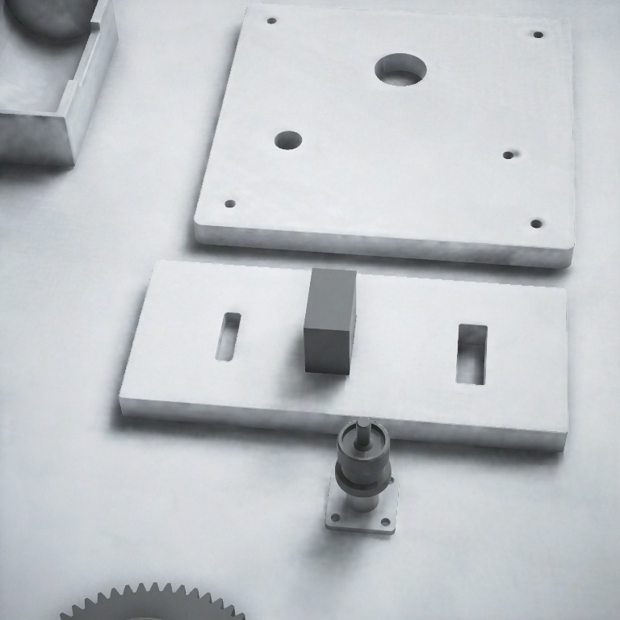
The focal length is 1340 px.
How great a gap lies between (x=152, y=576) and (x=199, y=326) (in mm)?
74

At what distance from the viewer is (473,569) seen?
0.323m

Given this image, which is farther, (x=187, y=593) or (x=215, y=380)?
(x=215, y=380)

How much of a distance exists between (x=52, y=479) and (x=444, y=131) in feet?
0.537

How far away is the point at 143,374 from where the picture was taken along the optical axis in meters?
0.355

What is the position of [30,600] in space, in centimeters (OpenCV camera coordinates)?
(-6.7, 6.9, 32.1)

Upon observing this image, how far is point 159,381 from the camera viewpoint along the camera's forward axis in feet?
1.160

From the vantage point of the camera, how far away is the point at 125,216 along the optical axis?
407 millimetres

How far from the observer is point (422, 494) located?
338mm

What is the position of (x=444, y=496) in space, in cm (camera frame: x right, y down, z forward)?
(3.4, 4.7, 33.7)

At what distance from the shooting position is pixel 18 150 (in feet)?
1.378

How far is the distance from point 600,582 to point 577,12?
227 millimetres

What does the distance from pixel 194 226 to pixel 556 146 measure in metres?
0.113

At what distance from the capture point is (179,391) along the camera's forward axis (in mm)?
351

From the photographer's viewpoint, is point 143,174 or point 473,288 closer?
point 473,288

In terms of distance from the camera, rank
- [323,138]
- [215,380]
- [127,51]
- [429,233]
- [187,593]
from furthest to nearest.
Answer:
[127,51] → [323,138] → [429,233] → [215,380] → [187,593]

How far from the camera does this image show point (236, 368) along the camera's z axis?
0.356 m
